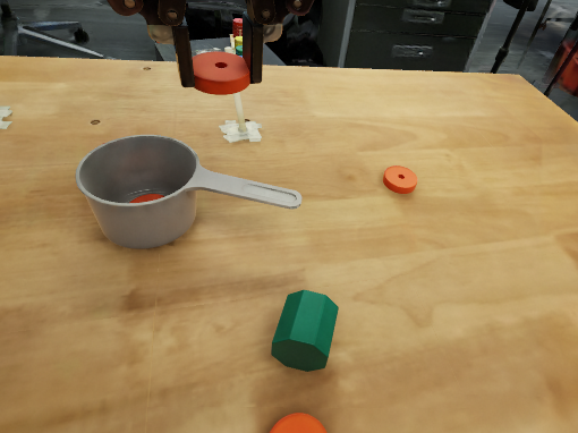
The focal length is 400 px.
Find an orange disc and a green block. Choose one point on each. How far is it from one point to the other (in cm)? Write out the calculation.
Orange disc: pixel (209, 67), depth ≈ 24.0 cm
Green block: pixel (309, 316), depth ≈ 26.3 cm
Gap across the image ≈ 16.8 cm
Depth gap = 26.3 − 24.0 = 2.3 cm
Distance = √(gap across the image² + depth gap²) = √(16.8² + 2.3²) = 17.0 cm
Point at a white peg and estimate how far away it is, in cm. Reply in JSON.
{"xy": [240, 128], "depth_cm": 46.1}
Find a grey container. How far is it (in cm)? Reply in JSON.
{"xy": [152, 220], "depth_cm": 30.0}
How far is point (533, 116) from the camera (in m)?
0.63
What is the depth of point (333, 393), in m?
0.27
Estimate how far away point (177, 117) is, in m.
0.47
